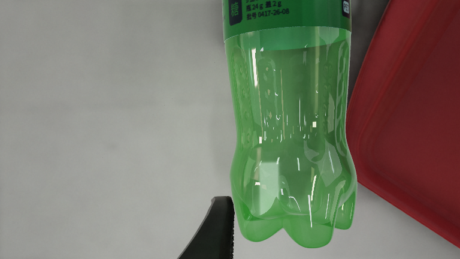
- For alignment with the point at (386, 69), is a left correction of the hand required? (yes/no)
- no
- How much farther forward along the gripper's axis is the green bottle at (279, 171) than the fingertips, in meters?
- 0.038 meters in the pointing direction.
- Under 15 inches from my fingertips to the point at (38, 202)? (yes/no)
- yes
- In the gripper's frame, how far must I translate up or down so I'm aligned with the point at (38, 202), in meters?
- In the gripper's frame, the vertical correction needed to align with the point at (38, 202) is 0.044 meters down.
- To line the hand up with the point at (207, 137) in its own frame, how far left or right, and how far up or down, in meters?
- The gripper should go 0.056 meters to the left and 0.012 meters down.
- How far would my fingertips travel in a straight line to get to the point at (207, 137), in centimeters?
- It's 11.1 centimeters.
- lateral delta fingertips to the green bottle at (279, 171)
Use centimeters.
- Just about 2.2 centimeters to the left.
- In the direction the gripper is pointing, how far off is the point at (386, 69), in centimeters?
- 9.5 centimeters forward.
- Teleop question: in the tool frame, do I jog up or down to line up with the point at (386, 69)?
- In the end effector's frame, pointing straight at the point at (386, 69) requires the gripper to move up.
